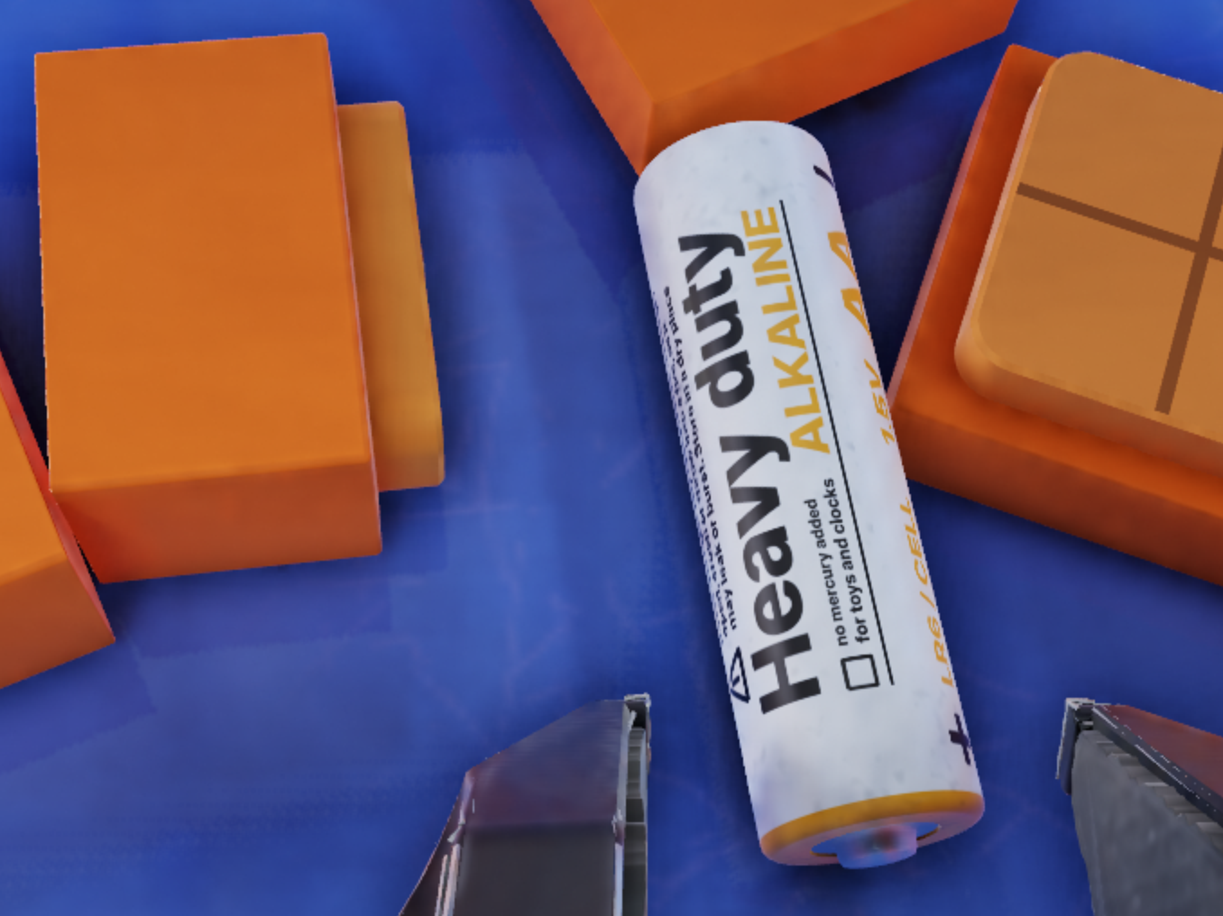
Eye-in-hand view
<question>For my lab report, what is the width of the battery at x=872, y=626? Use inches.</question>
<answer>Edge to edge, the battery at x=872, y=626 spans 0.5 inches.</answer>
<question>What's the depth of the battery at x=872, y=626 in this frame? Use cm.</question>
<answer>Seen from the camera, the battery at x=872, y=626 lies at a depth of 10.7 centimetres.</answer>
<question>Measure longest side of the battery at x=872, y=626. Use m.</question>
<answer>The true length of the battery at x=872, y=626, not its pixel size, is 0.050 metres.</answer>
